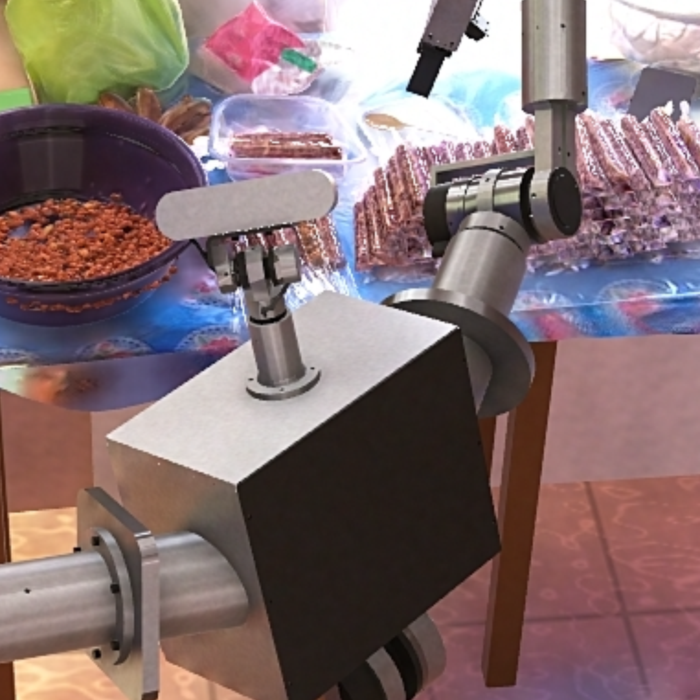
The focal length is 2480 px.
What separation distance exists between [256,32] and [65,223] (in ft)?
1.283

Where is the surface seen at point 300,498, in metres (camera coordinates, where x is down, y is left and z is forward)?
(0.127, 0.042, 2.117)

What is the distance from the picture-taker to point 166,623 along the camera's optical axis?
2105 mm

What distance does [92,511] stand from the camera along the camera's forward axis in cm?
213.4

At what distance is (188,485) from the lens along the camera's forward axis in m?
2.111

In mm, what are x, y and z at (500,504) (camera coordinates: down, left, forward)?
(211, -206, 3403)

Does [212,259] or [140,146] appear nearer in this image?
[212,259]

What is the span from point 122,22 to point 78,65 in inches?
2.91

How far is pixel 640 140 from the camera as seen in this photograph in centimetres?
289.7

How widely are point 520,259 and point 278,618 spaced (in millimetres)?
496

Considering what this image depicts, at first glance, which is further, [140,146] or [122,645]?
[140,146]

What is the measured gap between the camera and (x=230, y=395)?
2190 millimetres

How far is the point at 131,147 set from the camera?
2.923 metres

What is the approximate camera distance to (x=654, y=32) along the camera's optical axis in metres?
3.174

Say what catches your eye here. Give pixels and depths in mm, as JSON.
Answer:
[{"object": "purple plastic bowl", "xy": [105, 142], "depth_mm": 2933}, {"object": "green plastic bag", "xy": [101, 13], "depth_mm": 2979}]

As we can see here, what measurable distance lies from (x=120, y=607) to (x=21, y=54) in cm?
114.4

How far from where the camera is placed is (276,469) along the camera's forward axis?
6.846 feet

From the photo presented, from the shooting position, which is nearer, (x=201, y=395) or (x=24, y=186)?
(x=201, y=395)
